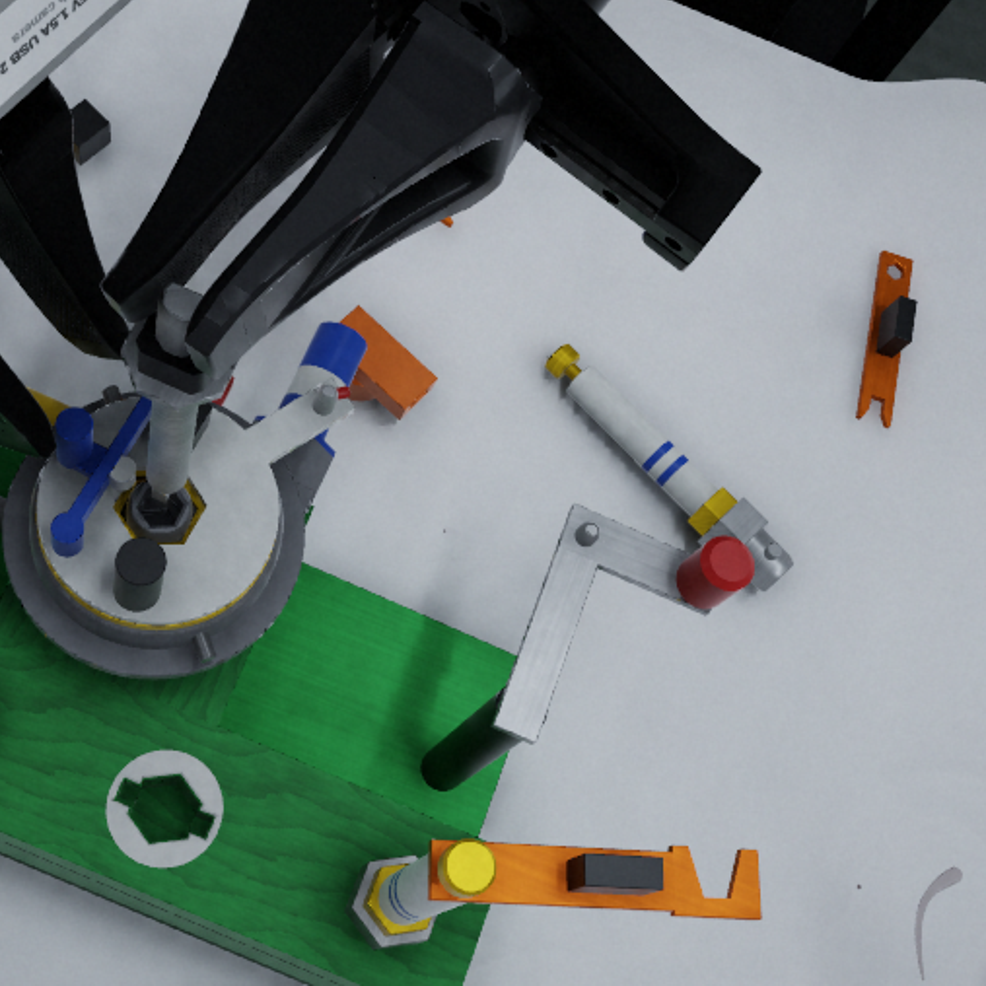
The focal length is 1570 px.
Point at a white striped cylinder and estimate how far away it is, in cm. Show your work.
Location: (594, 393)
Endpoints: (554, 353), (779, 579)
Size in the image = √((779 - 554)² + (579 - 353)²) = 319 px
True size ≈ 10.9 cm
Depth = focal length · true size / size in the image = 1570 · 10.9 / 319 = 53.6 cm
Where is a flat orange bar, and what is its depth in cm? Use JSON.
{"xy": [889, 306], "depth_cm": 59.3}
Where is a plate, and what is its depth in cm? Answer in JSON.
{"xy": [88, 502], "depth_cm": 38.8}
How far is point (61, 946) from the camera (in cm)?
46.3
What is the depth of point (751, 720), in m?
0.533
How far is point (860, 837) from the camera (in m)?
0.525
